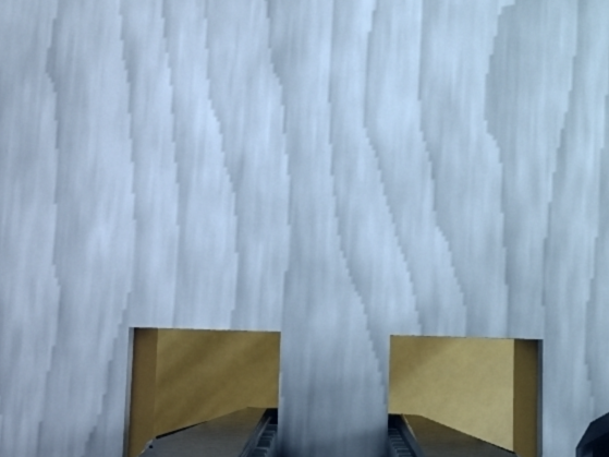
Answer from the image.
The camera's distance to the point at x=5, y=262 comes out to 80 mm.
The distance between the lens and the point at x=335, y=349 is 78 mm.
The camera is separated from the point at x=589, y=68 by 81 mm.
From the lens, the point at x=557, y=350 is about 77 mm away.
The range from the camera to the point at x=354, y=454 is 77 mm.
